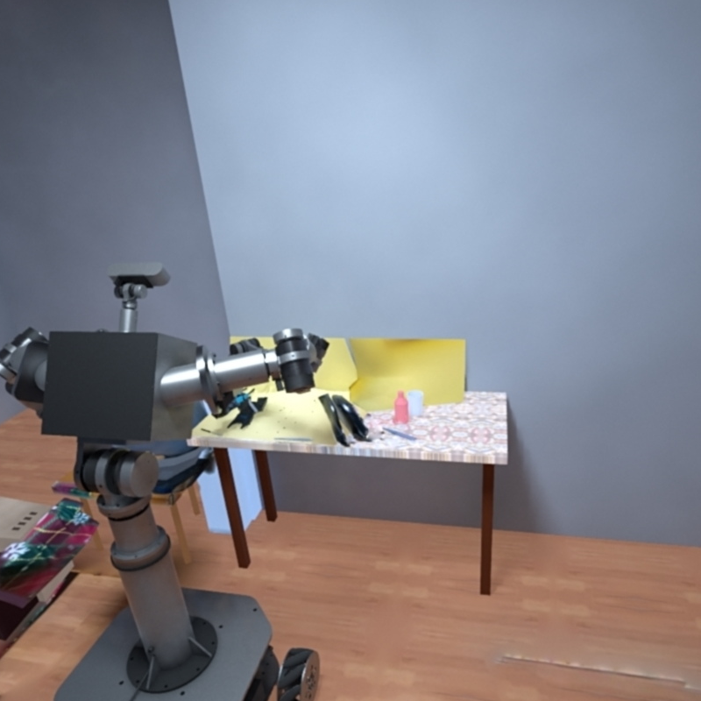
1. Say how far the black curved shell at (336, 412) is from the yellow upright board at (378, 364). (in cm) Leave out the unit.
33
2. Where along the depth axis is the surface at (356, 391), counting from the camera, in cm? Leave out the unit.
220
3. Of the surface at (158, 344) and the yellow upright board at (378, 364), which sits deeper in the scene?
yellow upright board at (378, 364)
